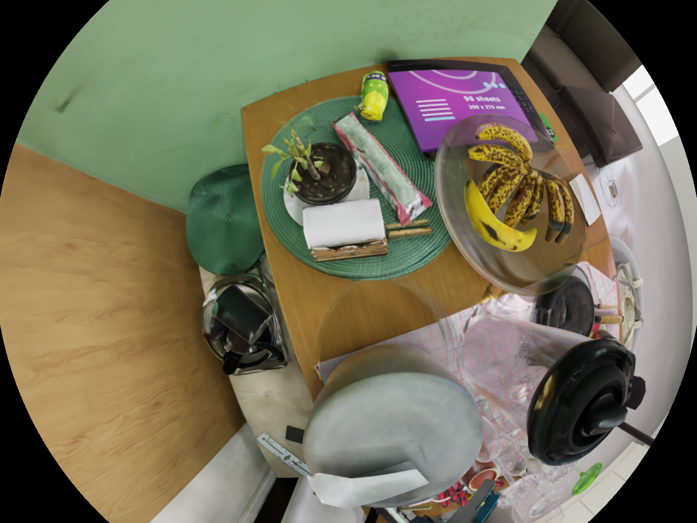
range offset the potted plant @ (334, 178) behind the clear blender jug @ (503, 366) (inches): 4.3
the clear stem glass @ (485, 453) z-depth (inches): 9.9
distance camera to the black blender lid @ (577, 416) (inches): 4.4
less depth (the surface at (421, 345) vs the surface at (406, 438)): surface at (406, 438)
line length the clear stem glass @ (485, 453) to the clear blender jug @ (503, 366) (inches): 6.9
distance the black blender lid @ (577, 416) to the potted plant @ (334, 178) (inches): 15.9
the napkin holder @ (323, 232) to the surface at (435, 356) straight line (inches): 10.8
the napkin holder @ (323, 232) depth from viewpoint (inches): 13.3
